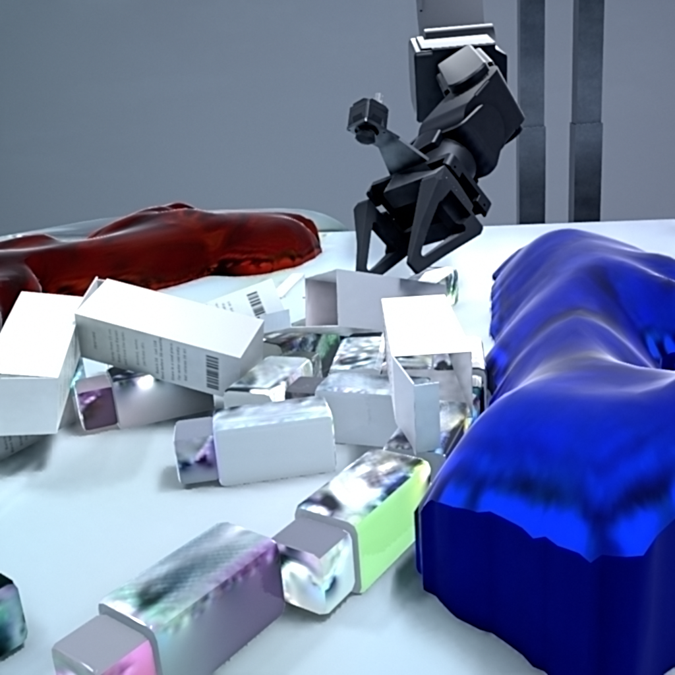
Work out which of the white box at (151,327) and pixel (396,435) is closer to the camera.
pixel (396,435)
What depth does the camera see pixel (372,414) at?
0.505 m
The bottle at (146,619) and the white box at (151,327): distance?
0.279 m
